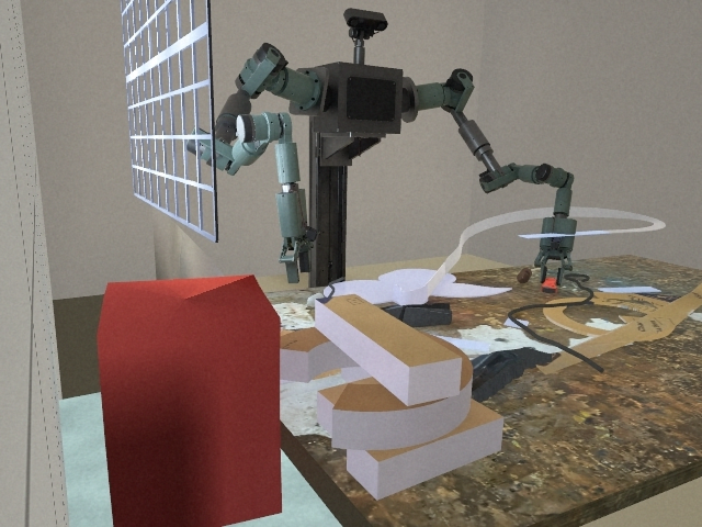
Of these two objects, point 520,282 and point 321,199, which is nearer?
point 520,282

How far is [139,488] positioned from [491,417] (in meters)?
0.443

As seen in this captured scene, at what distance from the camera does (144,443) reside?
22.71 inches

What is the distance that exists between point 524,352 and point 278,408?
1.879ft

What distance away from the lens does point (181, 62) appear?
808 millimetres

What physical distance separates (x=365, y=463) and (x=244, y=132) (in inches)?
27.38

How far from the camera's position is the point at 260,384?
611 millimetres

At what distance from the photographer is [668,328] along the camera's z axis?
3.965 ft

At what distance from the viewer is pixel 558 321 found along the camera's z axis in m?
1.247

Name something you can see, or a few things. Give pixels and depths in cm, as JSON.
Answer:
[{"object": "white cutout", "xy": [407, 280], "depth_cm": 160.1}, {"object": "brown ring cutout", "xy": [556, 318], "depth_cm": 126.3}, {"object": "long brown strip", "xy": [672, 315], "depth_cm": 129.7}, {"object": "red box", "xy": [156, 345], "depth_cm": 55.8}]

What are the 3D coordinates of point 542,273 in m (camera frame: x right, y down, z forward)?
(0.580, 0.032, 1.596)

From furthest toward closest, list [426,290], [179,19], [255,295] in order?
[426,290] → [179,19] → [255,295]

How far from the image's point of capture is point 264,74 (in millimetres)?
1534

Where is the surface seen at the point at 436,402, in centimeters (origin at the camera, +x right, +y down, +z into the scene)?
(10.3, 16.9, 64.0)

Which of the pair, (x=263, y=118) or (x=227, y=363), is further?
(x=263, y=118)

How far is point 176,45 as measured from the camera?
0.820 meters

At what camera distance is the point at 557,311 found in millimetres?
1323

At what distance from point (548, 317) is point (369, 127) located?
3.039 feet
